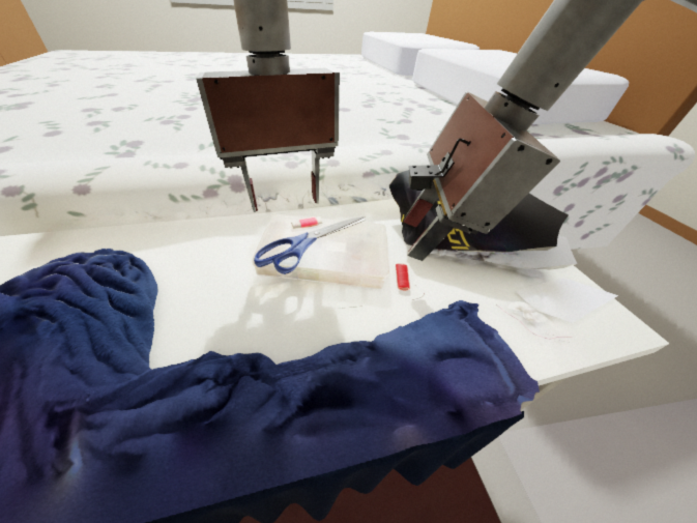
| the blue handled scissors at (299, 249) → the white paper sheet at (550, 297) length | 38 centimeters. |
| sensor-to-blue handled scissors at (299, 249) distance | 40 centimeters. |
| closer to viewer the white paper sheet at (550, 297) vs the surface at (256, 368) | The surface at (256, 368). |
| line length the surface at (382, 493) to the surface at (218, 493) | 49 centimeters. |
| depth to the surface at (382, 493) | 60 centimeters. |
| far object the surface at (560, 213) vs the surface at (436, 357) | The surface at (560, 213). |
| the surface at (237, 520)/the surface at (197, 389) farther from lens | The surface at (237, 520). |
